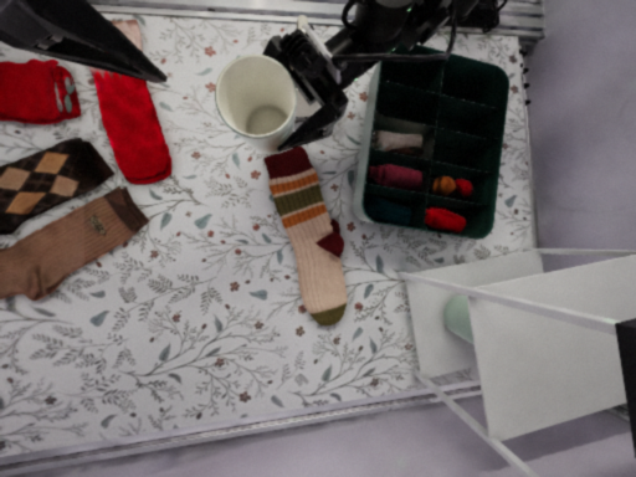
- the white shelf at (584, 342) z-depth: 38.6 cm
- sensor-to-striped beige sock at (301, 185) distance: 52.3 cm
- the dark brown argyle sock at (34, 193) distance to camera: 45.7 cm
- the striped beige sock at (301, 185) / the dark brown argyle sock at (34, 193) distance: 42.1 cm
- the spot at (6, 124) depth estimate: 45.9 cm
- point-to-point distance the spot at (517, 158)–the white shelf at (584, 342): 38.3 cm
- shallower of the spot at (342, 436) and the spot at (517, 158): the spot at (342, 436)
